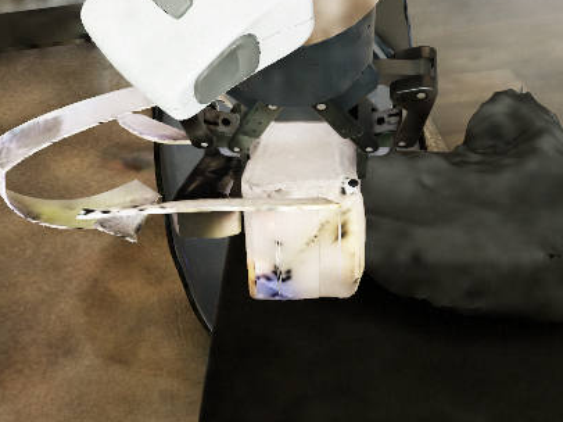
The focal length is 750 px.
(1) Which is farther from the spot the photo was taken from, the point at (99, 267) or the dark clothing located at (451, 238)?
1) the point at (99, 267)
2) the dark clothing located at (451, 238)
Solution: 1)
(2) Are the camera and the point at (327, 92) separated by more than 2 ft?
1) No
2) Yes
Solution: 1)
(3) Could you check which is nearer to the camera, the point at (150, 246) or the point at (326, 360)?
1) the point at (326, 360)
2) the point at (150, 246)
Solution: 1)
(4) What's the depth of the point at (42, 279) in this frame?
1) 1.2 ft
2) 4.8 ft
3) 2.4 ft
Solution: 2)
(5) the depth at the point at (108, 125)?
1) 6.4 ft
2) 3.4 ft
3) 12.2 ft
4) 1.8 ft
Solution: 1)
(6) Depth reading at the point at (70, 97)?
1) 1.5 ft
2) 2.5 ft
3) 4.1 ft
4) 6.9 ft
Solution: 4)
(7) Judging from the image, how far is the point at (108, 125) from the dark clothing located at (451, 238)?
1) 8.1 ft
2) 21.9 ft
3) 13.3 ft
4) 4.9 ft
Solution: 4)
